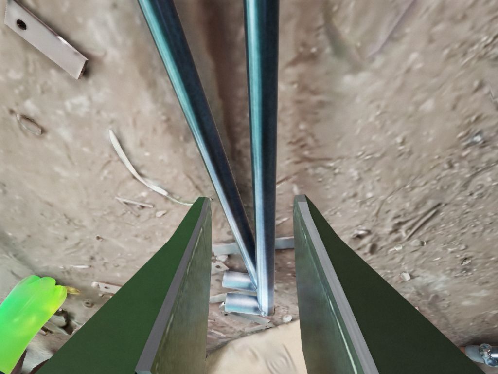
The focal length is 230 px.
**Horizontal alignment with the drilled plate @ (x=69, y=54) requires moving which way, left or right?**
Left!

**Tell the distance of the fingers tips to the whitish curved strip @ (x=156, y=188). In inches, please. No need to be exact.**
approx 6 in

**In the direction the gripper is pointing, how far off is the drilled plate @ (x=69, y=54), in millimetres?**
96 mm forward.

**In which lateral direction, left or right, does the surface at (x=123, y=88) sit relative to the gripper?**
Pretty sure it's left.

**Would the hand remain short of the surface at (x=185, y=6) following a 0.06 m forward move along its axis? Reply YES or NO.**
YES.

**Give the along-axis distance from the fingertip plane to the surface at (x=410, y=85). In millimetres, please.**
83 mm forward.

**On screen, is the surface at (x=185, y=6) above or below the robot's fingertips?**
The surface at (x=185, y=6) appears above the robot's fingertips in the photo.

